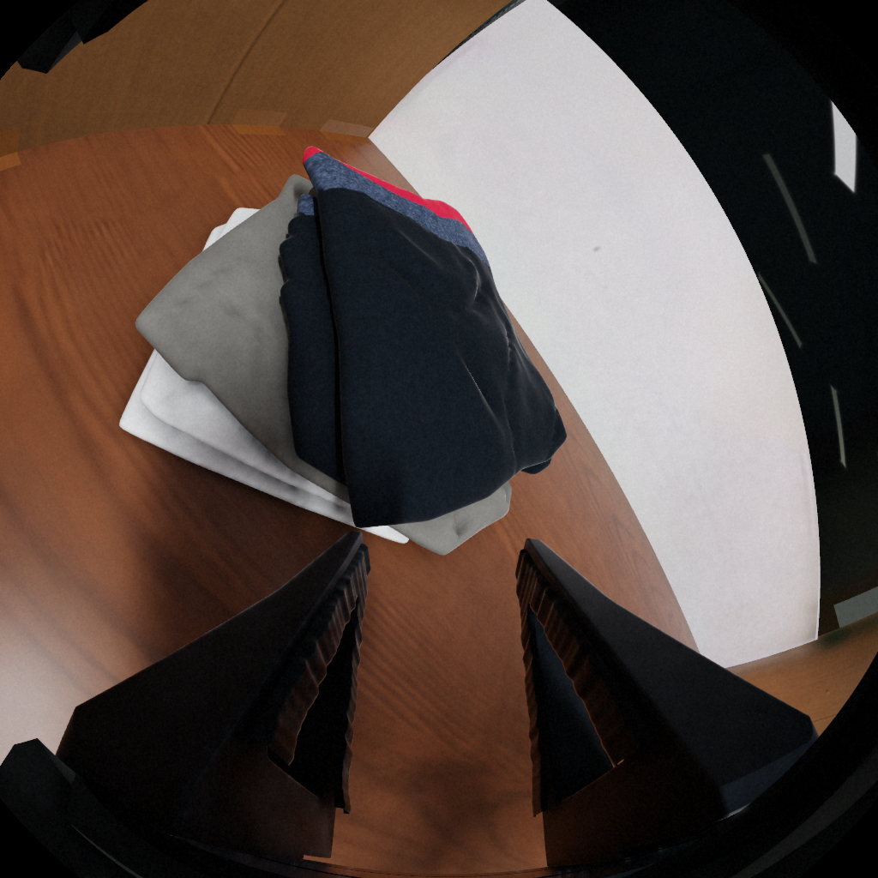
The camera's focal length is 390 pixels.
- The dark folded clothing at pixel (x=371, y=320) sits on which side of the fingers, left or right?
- left
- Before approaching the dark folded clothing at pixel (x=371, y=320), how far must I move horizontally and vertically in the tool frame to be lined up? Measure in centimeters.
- 3.7 cm left and 3.5 cm up
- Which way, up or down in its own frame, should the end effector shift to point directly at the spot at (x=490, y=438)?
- down
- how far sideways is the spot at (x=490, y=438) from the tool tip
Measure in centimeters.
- 2.5 cm right
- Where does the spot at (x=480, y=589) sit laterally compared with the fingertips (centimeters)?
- 3.0 cm right
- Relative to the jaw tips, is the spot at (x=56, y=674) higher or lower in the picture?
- lower
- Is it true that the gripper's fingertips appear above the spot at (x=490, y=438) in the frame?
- no
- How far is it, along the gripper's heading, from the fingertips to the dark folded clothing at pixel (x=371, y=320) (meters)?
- 0.123 m
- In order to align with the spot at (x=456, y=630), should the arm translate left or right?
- right
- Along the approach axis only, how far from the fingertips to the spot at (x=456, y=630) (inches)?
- 3.7 in
